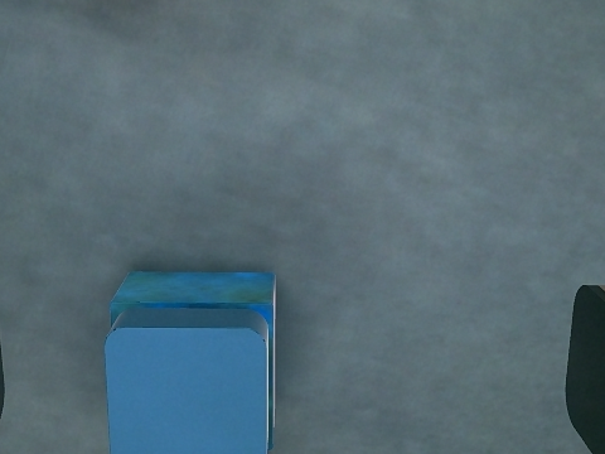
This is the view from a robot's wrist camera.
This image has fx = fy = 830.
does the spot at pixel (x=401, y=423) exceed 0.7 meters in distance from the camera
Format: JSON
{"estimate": false}

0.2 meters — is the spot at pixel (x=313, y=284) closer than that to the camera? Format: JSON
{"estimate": false}

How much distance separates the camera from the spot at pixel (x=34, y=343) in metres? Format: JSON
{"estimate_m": 0.358}

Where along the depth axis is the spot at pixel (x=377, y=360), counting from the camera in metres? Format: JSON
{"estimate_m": 0.361}

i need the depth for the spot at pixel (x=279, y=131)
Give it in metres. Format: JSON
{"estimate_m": 0.335}

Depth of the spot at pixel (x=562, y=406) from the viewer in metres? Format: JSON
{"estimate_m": 0.368}

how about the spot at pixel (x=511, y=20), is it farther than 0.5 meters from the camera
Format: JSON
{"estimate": false}

